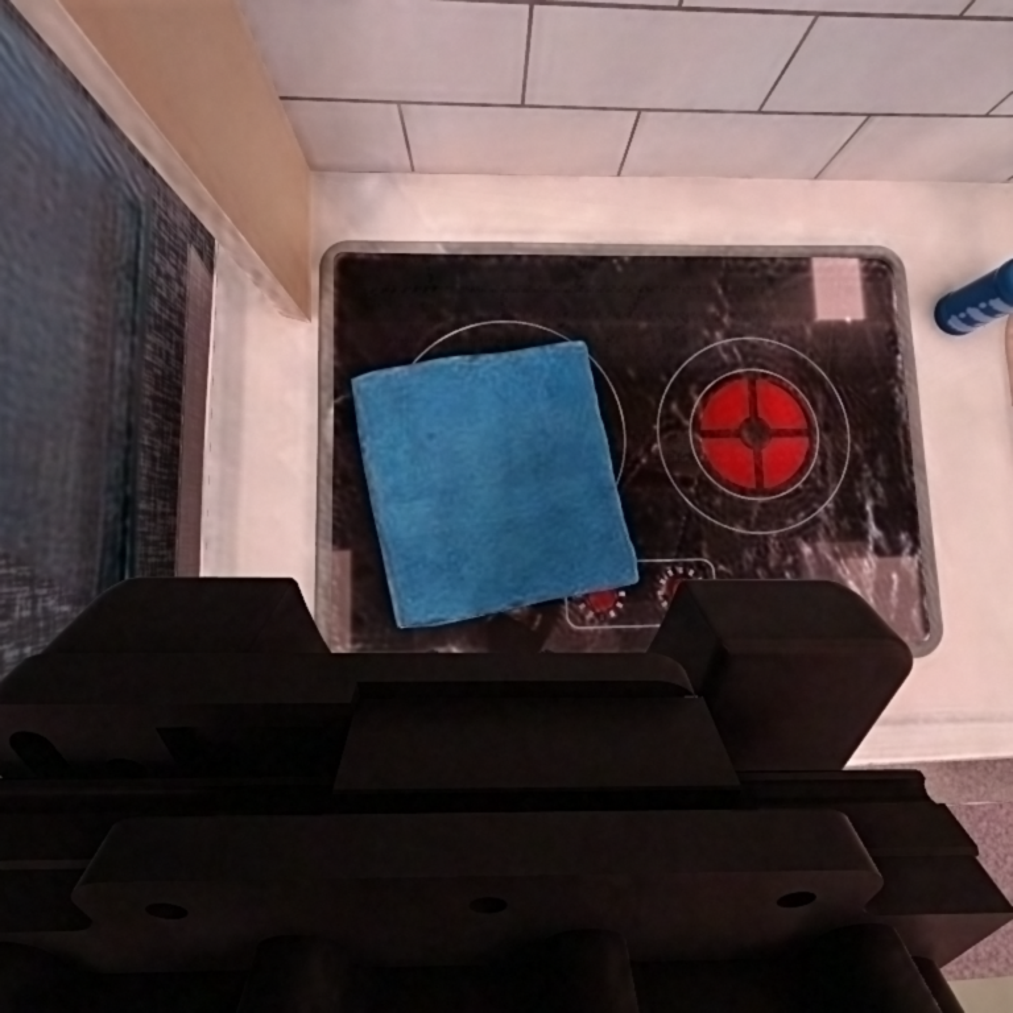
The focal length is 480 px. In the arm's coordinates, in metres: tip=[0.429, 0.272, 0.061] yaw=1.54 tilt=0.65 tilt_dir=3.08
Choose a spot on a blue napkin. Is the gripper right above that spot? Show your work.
Blue napkin: pixel (453, 534)
Where the gripper would land: (487, 635)
Gap right in the picture: about -0.015 m
Gap up in the picture: about 0.043 m
Picture right, in the arm's axes = (cos(yaw), sin(yaw)) = (cos(1.54), sin(1.54)) = (0.031, 1.000)
Picture up, in the arm's axes = (-sin(yaw), cos(yaw)) = (-1.000, 0.031)
Move = gap right * picture right + gap up * picture up = -0.015 * (0.031, 1.000) + 0.043 * (-1.000, 0.031) = (-0.043, -0.014) m
Goal = tip + move = (0.429, 0.272) + (-0.043, -0.014) = (0.386, 0.258) m
Length of the move = sqrt((-0.043)^2 + (-0.014)^2) = 0.045 m
Lined up (within 0.02 m)? 0.045 >= 0.02, so no
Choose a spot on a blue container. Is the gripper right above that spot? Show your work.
Blue container: pixel (976, 298)
Where the gripper would land: (487, 635)
Gap right in the picture: about 0.217 m
Gap up in the picture: about 0.148 m
Picture right, in the arm's axes = (cos(yaw), sin(yaw)) = (cos(1.54), sin(1.54)) = (0.031, 1.000)
Picture up, in the arm's axes = (-sin(yaw), cos(yaw)) = (-1.000, 0.031)
Move = gap right * picture right + gap up * picture up = 0.217 * (0.031, 1.000) + 0.148 * (-1.000, 0.031) = (-0.141, 0.222) m
Goal = tip + move = (0.429, 0.272) + (-0.141, 0.222) = (0.288, 0.494) m
Length of the move = sqrt((-0.141)^2 + 0.222^2) = 0.263 m
Lined up (within 0.02 m)? 0.263 >= 0.02, so no
